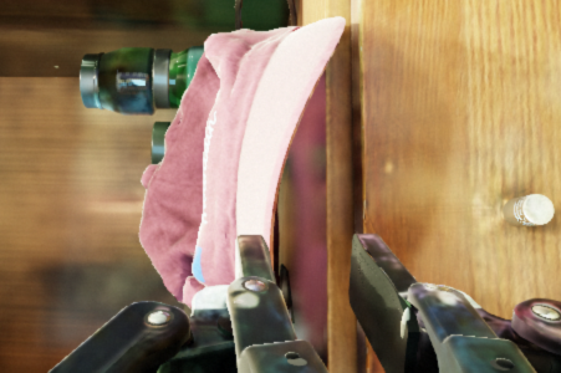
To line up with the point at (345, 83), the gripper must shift right.
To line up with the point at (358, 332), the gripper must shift right.
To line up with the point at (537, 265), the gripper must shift right.
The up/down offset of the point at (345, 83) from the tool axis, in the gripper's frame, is 39 mm up.
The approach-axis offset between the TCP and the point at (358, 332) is 57 mm.
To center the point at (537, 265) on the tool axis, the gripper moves 100 mm right and 25 mm down.
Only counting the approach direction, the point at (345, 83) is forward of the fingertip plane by 102 mm.
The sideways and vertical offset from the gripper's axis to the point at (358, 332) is 34 mm right and 55 mm down.
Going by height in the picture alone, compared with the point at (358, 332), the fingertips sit higher.
